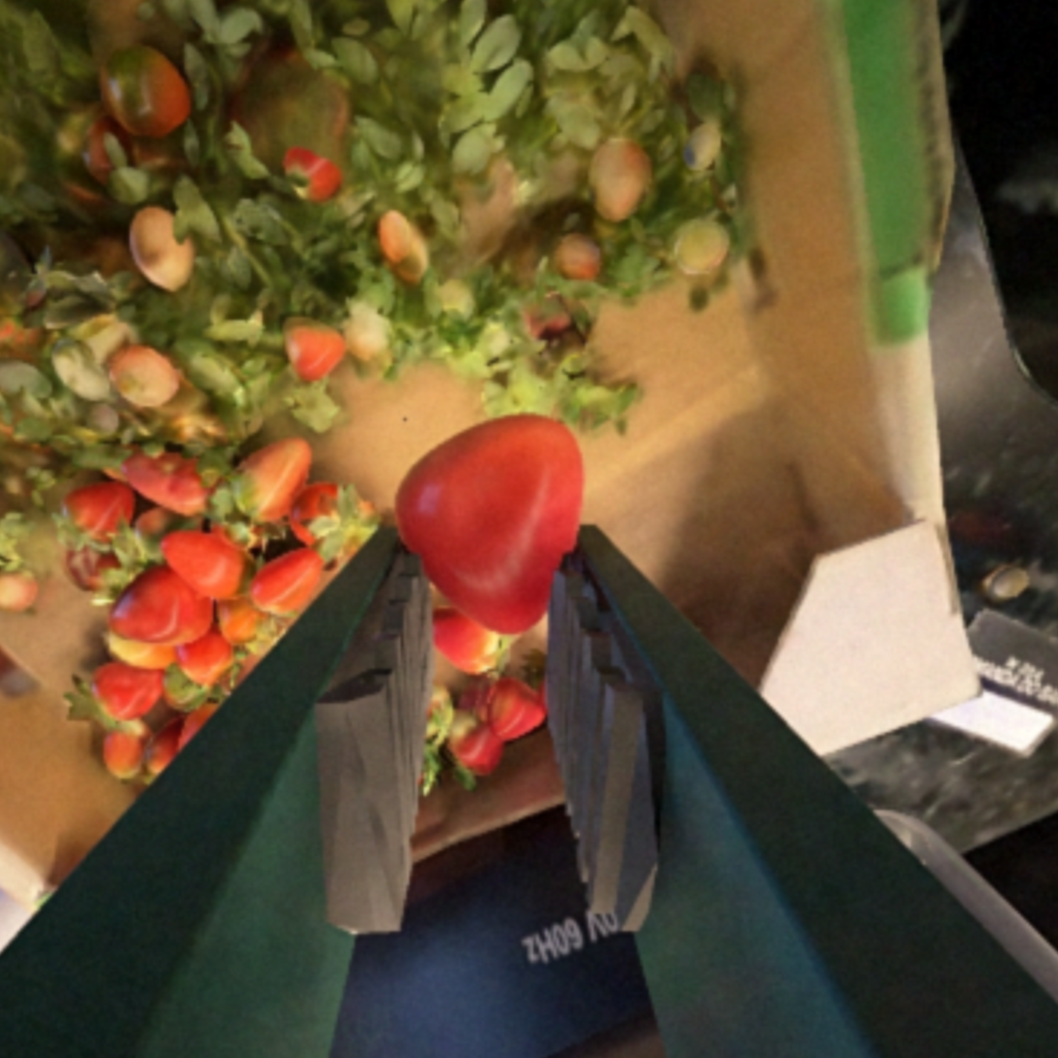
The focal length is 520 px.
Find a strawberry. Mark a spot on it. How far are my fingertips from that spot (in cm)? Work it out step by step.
Where the fingertips would meet: pixel (488, 603), depth ≈ 8.0 cm
Strawberry: pixel (214, 575), depth ≈ 18.4 cm
Ahead = object depth - fingertip depth = 18.4 - 8.0 = 10.4 cm
Right of the fingertips ≈ -9.8 cm
Down from the fingertips ≈ -0.6 cm
Straight-line distance = √(ahead² + right² + down²) = √(10.4² + (-9.8)² + (-0.6)²) = 14.3 cm
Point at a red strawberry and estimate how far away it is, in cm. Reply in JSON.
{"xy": [497, 505], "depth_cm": 5.8}
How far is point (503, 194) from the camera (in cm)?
16.2
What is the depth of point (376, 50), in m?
0.13
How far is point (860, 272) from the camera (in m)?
0.13
